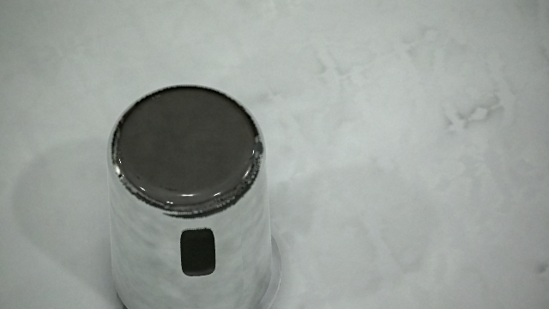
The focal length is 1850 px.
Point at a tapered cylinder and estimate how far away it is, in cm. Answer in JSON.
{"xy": [171, 148], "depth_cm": 47.4}
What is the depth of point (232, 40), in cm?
57.7
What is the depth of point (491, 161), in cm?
55.2
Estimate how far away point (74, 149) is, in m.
0.553
